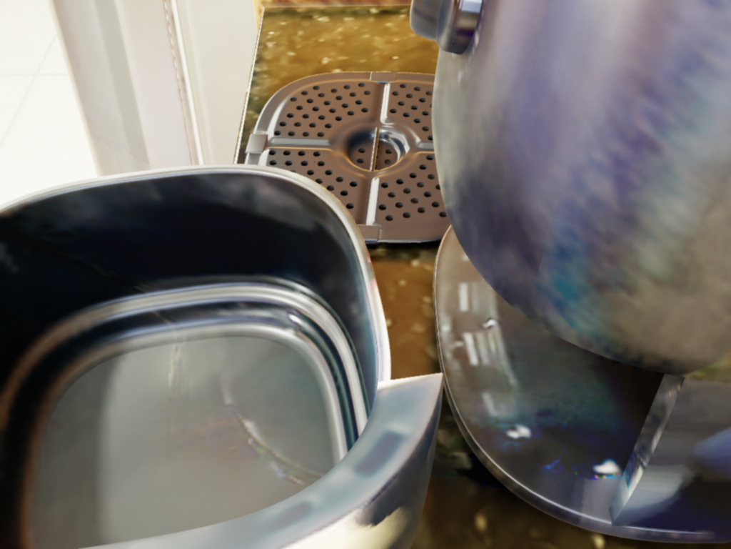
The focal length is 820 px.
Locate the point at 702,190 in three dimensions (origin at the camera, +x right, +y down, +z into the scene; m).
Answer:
(0.082, -0.020, 0.200)

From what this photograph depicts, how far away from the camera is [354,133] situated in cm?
51.5

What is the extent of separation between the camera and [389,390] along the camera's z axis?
277 millimetres

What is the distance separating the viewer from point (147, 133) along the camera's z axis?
0.834 meters

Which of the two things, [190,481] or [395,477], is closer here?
[395,477]

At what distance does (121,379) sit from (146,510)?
0.073 metres

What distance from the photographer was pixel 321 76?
21.87 inches

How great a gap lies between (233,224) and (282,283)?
42mm

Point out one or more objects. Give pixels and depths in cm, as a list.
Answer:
- perforated basket tray (425,226): 45.6 cm

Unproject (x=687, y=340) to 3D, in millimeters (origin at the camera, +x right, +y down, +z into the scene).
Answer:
(90, 18, 229)

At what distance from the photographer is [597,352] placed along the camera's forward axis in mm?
245

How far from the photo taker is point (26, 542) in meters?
0.341

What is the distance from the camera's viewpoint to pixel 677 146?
196 millimetres

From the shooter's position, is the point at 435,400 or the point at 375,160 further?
the point at 375,160

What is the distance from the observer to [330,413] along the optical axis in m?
0.382

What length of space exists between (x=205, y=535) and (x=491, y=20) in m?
0.172

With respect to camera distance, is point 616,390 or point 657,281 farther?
point 616,390

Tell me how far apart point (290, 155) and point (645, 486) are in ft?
0.973
